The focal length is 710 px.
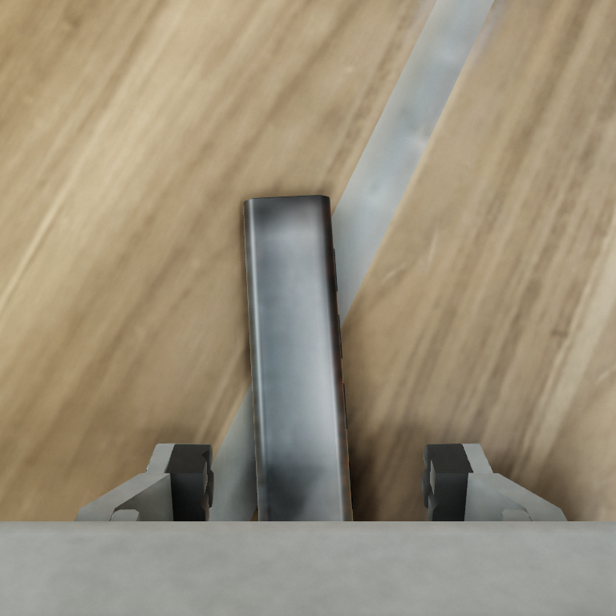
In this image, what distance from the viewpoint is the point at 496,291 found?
0.23 m

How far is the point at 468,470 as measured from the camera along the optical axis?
0.585ft

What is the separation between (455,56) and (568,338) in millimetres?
102

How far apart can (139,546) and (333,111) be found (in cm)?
15.7

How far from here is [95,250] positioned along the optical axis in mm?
229

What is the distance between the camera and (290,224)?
0.22 metres

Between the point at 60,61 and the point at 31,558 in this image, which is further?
the point at 60,61

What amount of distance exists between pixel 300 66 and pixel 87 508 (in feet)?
0.52

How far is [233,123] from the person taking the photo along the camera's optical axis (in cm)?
23.8

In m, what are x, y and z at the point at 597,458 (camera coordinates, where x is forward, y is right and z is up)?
(0.222, 0.090, -0.047)

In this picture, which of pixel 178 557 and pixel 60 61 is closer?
pixel 178 557

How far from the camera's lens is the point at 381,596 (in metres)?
0.12

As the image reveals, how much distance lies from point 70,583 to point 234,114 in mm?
160

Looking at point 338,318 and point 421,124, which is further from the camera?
point 421,124

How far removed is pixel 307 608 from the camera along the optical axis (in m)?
0.12

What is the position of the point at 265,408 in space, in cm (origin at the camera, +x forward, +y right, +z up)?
(21.0, -1.3, -3.0)

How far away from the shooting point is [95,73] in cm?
24.0
